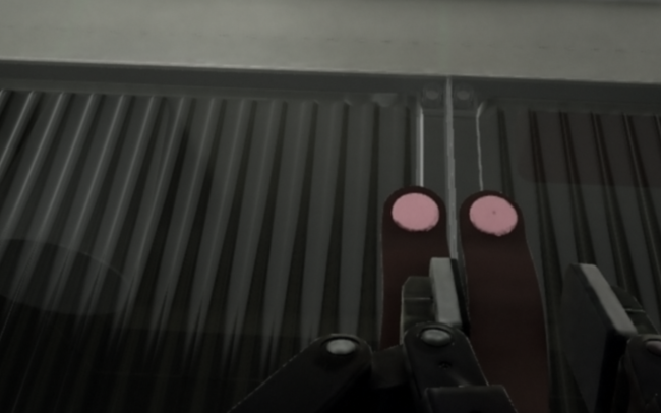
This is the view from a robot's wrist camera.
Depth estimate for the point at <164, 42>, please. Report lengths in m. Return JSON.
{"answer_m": 0.256}
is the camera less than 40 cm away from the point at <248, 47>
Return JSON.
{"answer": true}
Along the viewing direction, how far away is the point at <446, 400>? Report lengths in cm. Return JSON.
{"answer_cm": 9.6}
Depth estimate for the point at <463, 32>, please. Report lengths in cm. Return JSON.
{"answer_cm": 25.4}
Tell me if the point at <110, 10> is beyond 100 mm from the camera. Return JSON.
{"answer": true}
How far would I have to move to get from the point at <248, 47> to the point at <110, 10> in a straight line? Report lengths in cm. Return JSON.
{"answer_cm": 6.2}
